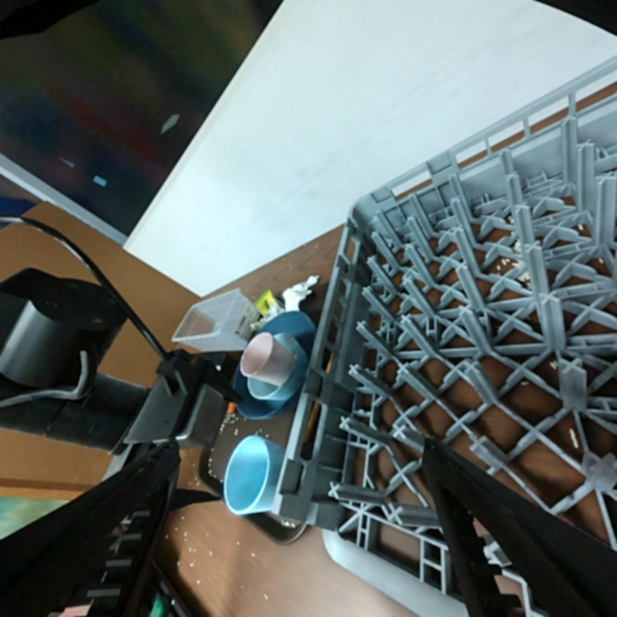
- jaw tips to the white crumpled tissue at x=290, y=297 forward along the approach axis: 44 cm
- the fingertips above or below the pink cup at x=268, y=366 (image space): Below
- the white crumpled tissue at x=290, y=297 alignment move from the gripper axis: Left 4 cm, down 4 cm
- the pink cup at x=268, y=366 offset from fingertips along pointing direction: 26 cm
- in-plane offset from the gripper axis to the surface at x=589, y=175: Right 28 cm, up 14 cm
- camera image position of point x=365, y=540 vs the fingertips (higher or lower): Lower
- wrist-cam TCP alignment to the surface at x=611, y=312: Right 28 cm, up 1 cm
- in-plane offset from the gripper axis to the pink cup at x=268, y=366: Left 6 cm, down 11 cm
